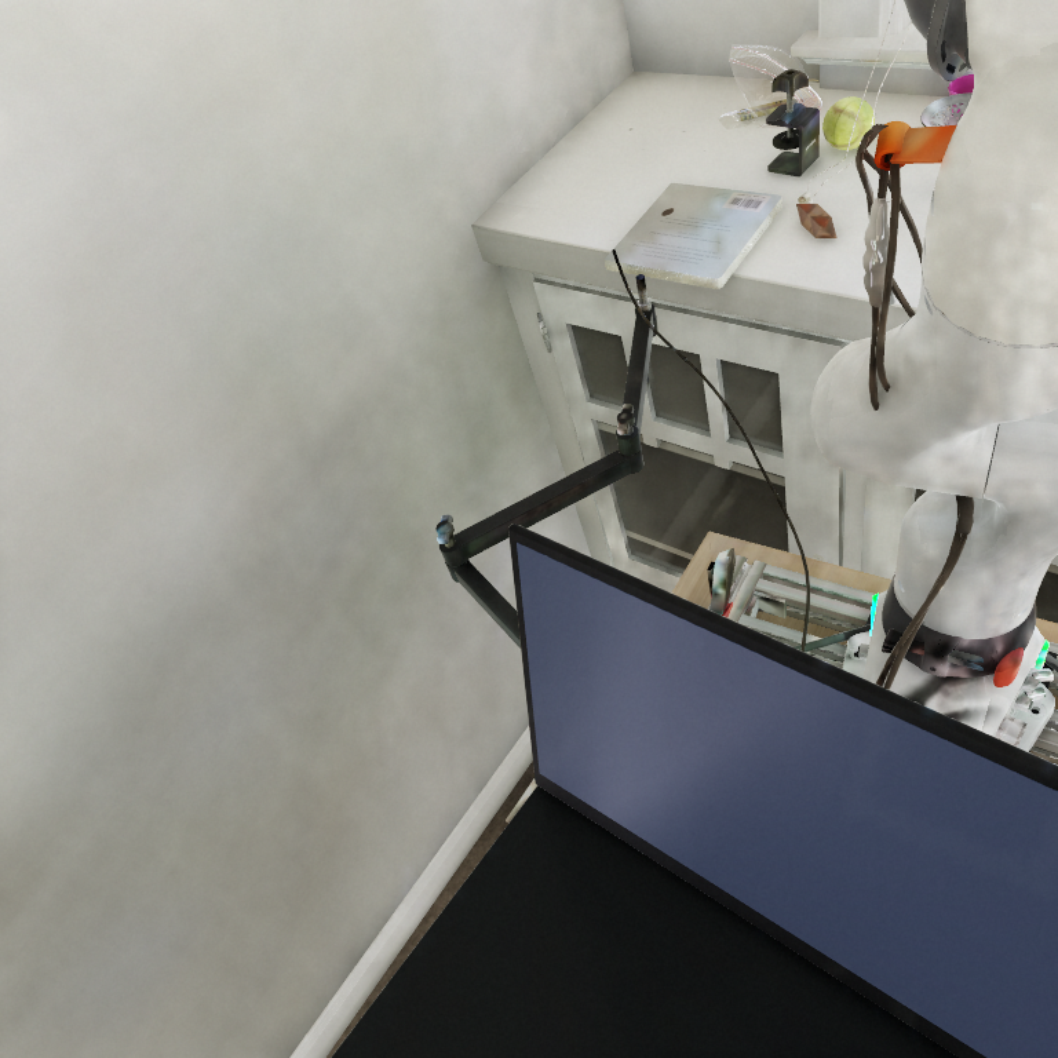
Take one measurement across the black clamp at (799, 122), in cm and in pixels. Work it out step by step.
True size ≈ 6.8 cm
Opposite edges: (765, 122), (819, 122)
Size in pixels = 819 - 765 = 54 px
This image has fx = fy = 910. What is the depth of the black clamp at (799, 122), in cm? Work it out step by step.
Distance from the camera = focal length * true size / size in pixels = 910 * 6.8 / 54 = 114.6 cm
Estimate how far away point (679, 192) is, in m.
1.206
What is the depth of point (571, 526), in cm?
179.7
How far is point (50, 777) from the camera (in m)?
1.031
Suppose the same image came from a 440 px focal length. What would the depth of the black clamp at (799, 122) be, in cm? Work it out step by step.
Distance from the camera = focal length * true size / size in pixels = 440 * 6.8 / 54 = 55.4 cm
